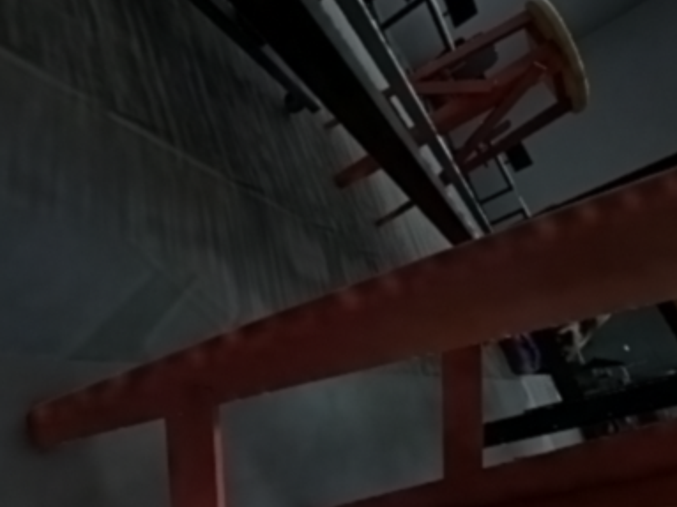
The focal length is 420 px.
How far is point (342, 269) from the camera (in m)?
1.038
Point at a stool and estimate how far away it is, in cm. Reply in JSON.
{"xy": [554, 45], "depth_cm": 105.3}
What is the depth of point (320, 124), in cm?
140.5
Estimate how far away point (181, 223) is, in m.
0.602
